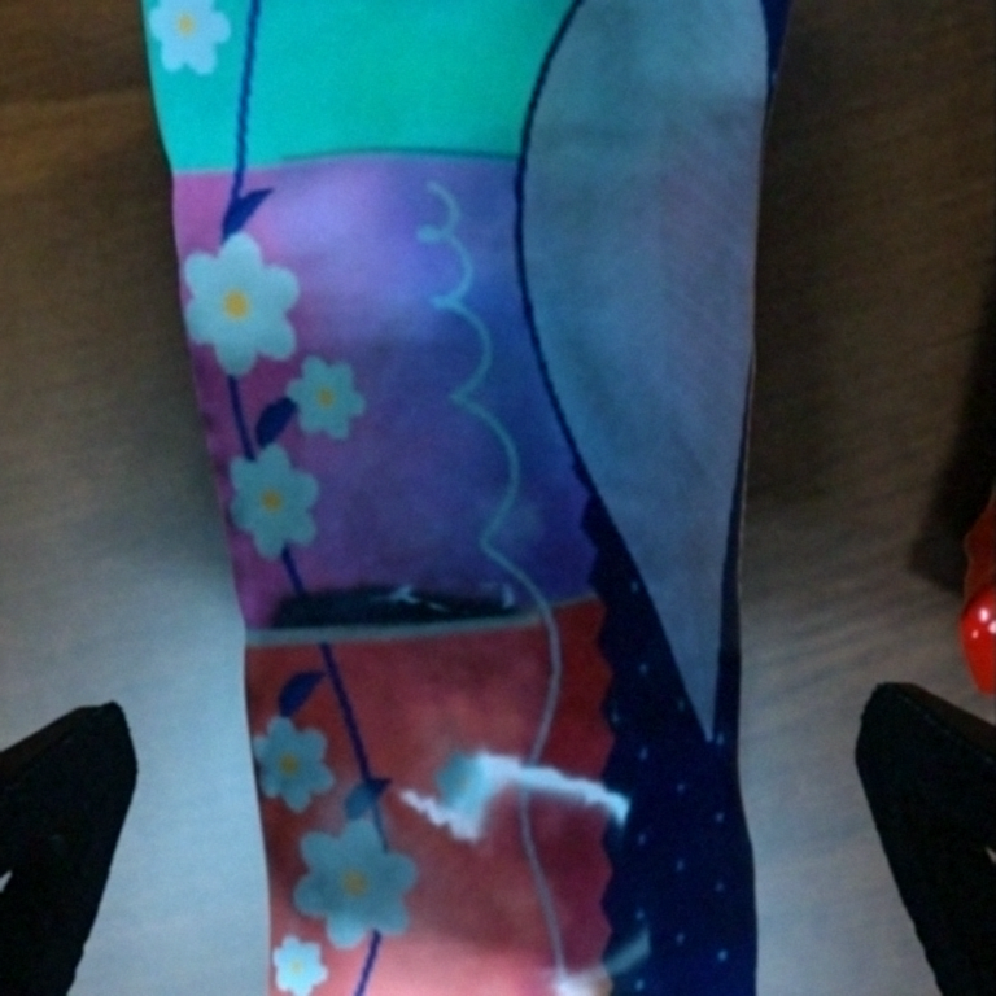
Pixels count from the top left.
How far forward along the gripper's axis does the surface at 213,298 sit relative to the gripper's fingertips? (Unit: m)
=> 0.012 m.
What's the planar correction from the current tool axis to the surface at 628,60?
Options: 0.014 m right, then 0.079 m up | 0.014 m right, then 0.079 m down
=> 0.014 m right, then 0.079 m up
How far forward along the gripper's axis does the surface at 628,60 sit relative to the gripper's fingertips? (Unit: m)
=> 0.016 m.
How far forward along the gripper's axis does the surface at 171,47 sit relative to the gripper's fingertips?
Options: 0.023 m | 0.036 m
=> 0.023 m
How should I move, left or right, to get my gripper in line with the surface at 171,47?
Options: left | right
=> left
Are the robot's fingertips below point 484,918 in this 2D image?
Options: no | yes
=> no
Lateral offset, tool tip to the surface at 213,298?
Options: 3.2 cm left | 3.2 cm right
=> 3.2 cm left
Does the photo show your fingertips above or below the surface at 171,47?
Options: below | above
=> below
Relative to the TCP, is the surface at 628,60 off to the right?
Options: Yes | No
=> Yes
